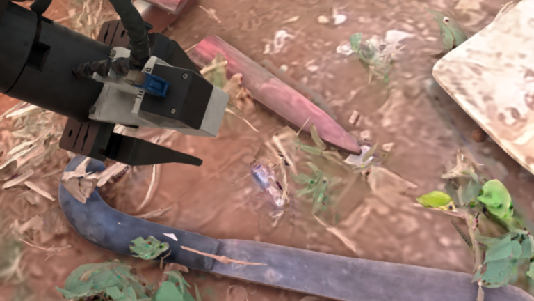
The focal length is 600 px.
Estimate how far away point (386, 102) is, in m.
0.59
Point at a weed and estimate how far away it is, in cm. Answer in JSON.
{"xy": [90, 288], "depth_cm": 49.4}
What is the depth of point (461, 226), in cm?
53.4
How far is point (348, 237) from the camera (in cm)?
53.9
